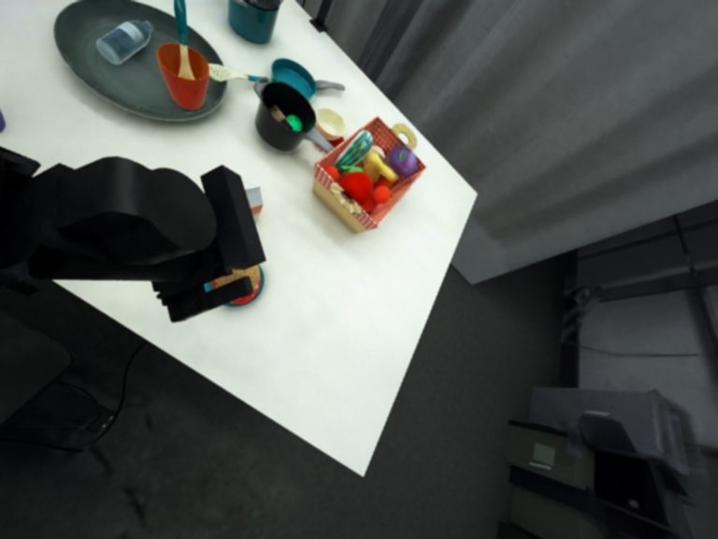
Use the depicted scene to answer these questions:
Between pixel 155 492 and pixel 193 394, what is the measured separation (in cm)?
30.5

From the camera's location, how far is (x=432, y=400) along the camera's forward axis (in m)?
1.533

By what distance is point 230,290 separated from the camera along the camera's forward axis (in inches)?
11.39

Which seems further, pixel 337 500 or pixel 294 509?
pixel 337 500

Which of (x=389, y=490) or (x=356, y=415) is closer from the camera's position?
(x=356, y=415)

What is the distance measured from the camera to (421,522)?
1.295m

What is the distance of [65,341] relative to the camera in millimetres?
896

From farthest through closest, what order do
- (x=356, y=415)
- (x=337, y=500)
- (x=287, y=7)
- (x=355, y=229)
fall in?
(x=337, y=500)
(x=287, y=7)
(x=355, y=229)
(x=356, y=415)

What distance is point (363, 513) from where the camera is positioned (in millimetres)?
1183

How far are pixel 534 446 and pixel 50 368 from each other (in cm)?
208.5

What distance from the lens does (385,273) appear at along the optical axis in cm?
64.7

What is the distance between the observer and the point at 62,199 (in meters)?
0.150

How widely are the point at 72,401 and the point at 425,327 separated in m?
1.561

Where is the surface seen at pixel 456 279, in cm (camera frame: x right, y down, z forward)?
(71.9, 7.2, 193.9)

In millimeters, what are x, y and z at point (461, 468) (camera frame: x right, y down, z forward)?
(580, 1126, 1493)

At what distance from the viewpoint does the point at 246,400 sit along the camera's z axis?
43.2cm

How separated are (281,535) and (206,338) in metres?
1.094
